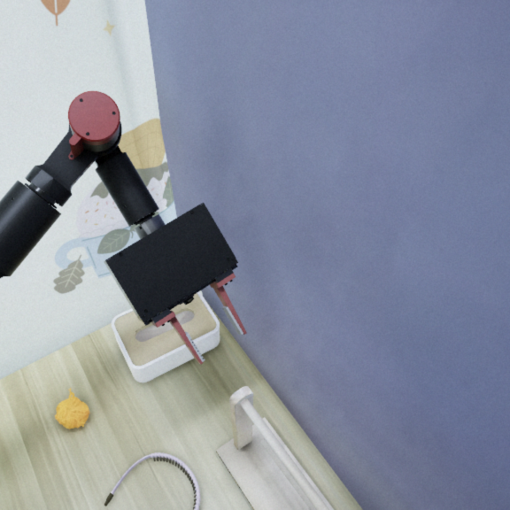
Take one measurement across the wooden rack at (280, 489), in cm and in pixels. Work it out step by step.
True size ≈ 10.3 cm
Edges: (236, 483), (288, 448)
Apparent size = √((288 - 236)² + (483 - 448)²) = 63 px
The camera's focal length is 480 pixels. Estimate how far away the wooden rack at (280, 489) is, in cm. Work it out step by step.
Distance from the camera = focal length × true size / apparent size = 480 × 10.3 / 63 = 78.5 cm
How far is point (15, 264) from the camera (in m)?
0.524
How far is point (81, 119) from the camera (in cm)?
49.8
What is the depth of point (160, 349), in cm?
86.9
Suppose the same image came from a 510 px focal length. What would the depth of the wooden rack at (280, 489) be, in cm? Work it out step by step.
Distance from the camera = focal length × true size / apparent size = 510 × 10.3 / 63 = 83.4 cm
